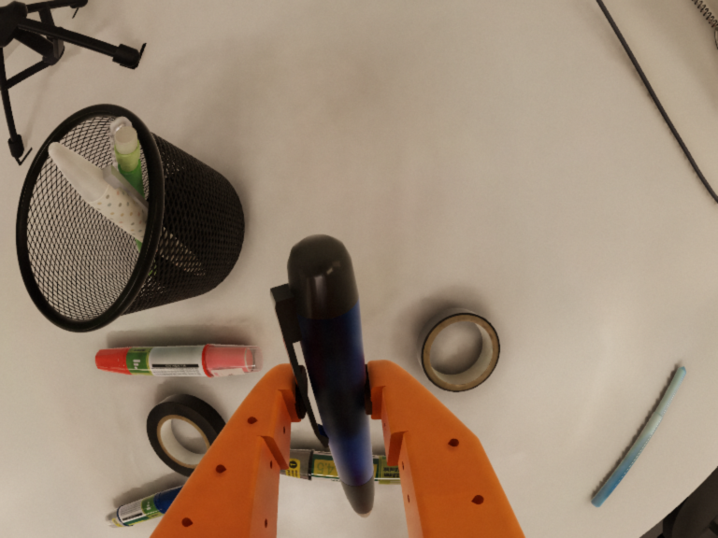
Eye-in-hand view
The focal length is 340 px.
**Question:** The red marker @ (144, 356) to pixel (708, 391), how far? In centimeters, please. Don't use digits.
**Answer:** fifty centimetres

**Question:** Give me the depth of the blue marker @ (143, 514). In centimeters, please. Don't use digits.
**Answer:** eighteen centimetres

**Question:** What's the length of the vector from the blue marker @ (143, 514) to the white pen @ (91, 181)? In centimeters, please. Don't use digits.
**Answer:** twenty-seven centimetres

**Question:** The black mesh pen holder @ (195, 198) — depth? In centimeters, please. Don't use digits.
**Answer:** thirteen centimetres

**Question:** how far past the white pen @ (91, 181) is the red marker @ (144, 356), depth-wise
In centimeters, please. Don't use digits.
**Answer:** eleven centimetres

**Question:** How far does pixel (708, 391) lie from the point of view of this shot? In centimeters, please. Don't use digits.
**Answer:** twenty centimetres

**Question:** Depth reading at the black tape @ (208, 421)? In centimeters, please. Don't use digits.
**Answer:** eighteen centimetres

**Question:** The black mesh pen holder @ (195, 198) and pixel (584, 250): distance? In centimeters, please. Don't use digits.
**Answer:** twenty-three centimetres

